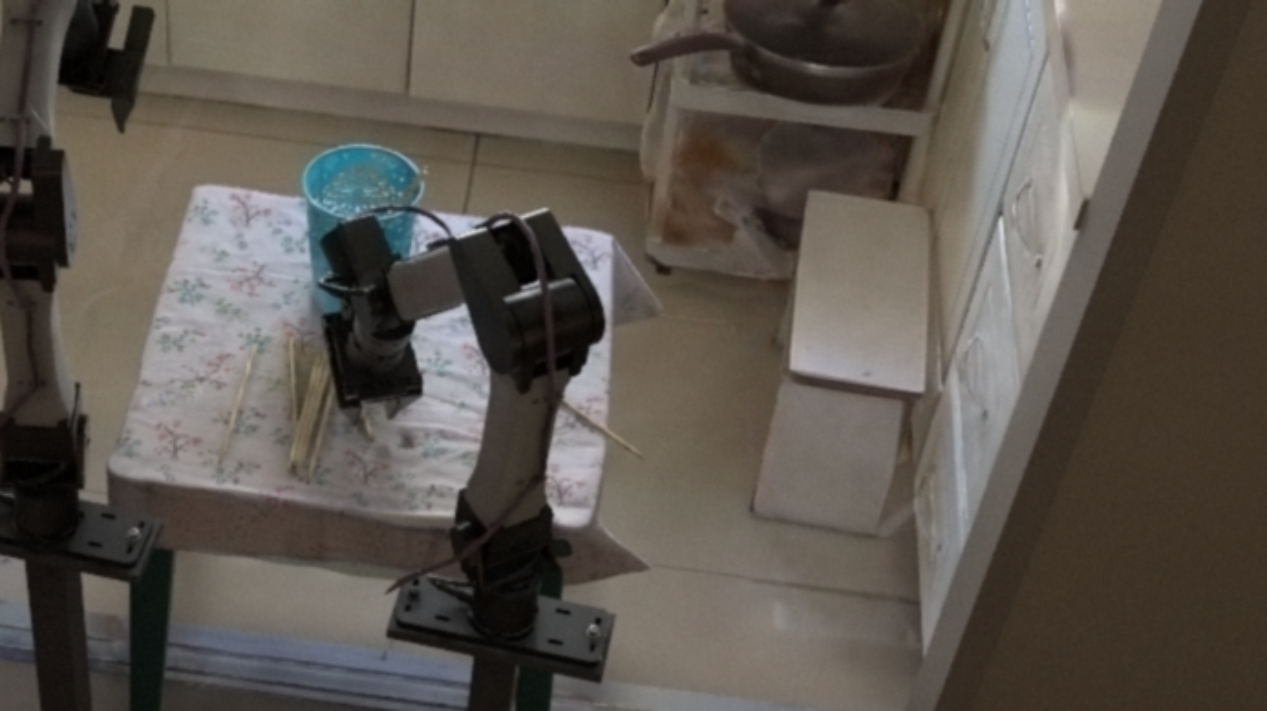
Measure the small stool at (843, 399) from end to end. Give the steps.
Physical size ≈ 43.9 cm
Edge pixels: (822, 525), (878, 199)
Size in pixels = √((878 - 822)² + (525 - 199)²) = 331 px
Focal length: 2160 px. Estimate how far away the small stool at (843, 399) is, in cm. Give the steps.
Distance from the camera = focal length × physical size / size in pixels = 2160 × 43.9 / 331 = 286.5 cm
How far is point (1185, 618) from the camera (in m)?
2.266
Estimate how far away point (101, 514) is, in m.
2.148
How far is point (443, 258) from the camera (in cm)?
189.1
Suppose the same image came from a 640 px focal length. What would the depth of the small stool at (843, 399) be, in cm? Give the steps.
Distance from the camera = focal length × physical size / size in pixels = 640 × 43.9 / 331 = 84.9 cm
